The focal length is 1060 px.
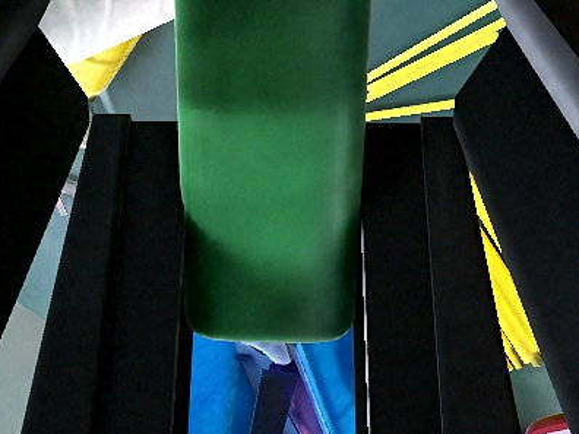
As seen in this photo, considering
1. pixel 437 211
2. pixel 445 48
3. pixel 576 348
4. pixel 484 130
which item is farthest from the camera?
pixel 445 48

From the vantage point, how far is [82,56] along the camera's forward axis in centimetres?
52.0

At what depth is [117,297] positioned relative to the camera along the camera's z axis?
0.119 metres

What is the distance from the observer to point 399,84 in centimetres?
55.8

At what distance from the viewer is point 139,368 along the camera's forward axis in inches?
4.52

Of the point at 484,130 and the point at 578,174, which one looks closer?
the point at 578,174

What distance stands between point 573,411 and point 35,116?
0.178ft

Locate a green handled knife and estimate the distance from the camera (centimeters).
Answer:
(282,262), 12.6 centimeters

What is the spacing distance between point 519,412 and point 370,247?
0.546 meters

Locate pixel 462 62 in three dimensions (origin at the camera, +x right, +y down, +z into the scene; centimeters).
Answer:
(8.5, -7.6, 52.4)

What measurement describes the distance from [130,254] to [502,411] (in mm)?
45

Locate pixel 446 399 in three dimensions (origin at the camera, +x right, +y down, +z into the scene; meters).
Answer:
(0.017, 0.019, 0.113)

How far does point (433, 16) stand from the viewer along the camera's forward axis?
52.1 cm

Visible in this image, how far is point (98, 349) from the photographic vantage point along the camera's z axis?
11.5cm

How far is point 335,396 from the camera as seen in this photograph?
629 millimetres

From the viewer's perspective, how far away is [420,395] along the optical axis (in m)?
0.114

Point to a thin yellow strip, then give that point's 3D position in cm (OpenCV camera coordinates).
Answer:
[461, 43], at (8.3, -8.4, 51.4)

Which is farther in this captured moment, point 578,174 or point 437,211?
point 437,211
